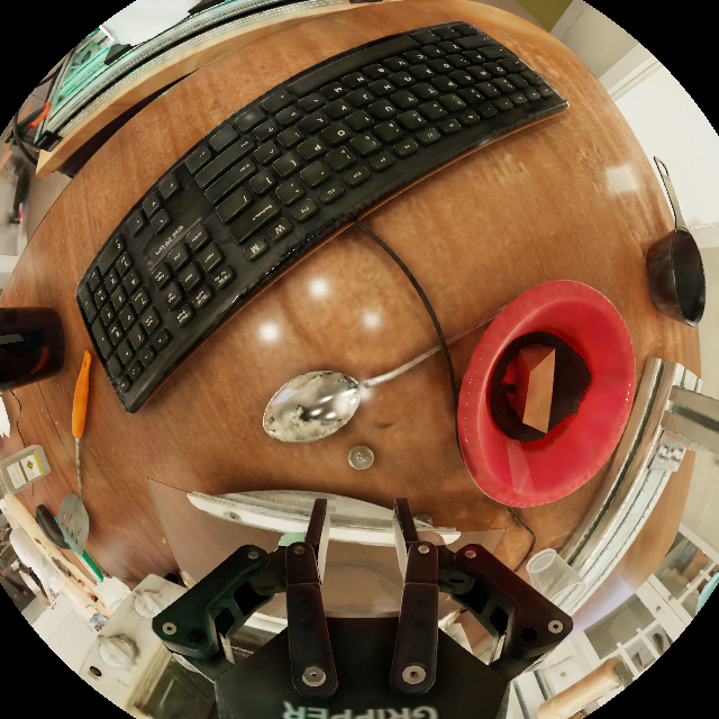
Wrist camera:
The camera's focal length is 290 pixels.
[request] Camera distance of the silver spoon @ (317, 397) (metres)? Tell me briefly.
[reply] The camera is separated from the silver spoon @ (317, 397) by 0.191 m.
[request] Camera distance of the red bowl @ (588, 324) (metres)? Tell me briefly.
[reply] The camera is separated from the red bowl @ (588, 324) by 0.149 m.
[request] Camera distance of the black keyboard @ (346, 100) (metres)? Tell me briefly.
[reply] The camera is separated from the black keyboard @ (346, 100) by 0.145 m.
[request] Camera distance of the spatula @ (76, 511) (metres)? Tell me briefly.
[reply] The camera is separated from the spatula @ (76, 511) by 0.217 m.
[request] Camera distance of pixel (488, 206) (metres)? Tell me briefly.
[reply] The camera is separated from pixel (488, 206) by 0.172 m.
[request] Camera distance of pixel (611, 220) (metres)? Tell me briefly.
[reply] The camera is separated from pixel (611, 220) by 0.168 m.
